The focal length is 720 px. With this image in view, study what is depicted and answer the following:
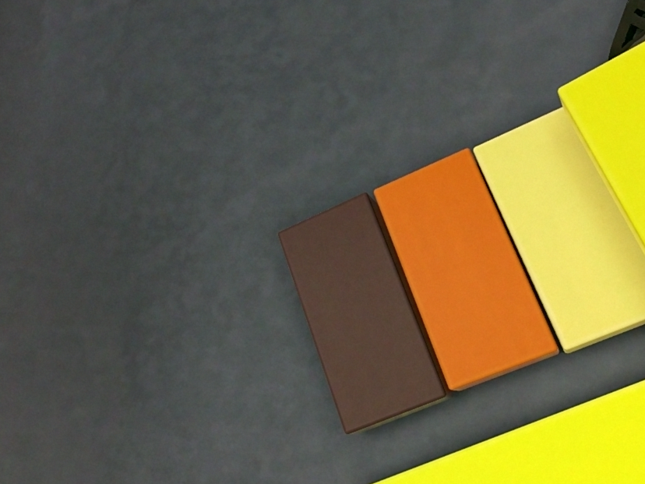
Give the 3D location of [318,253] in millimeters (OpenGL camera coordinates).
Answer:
(-1, -3, -198)

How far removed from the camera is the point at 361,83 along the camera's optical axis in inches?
8.68

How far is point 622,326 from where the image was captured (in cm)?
16.8

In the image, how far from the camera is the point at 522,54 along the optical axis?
8.08 inches

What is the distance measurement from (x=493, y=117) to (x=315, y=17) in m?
0.068

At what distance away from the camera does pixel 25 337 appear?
24.2cm

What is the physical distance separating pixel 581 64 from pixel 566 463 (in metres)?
0.108

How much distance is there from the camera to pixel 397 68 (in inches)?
8.56

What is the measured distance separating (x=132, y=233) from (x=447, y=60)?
11.5 centimetres

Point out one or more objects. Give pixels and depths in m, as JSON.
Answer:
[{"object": "orange block", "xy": [456, 282], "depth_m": 0.183}]

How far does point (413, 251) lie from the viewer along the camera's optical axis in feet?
0.620

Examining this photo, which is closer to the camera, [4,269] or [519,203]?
[519,203]

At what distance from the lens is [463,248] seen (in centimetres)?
18.5

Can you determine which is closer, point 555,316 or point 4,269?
point 555,316

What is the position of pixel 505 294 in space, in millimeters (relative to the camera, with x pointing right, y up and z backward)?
(46, -13, -179)

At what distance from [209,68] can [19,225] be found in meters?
0.087

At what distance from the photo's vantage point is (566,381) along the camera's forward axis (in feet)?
0.600

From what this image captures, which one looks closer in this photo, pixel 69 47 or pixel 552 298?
pixel 552 298
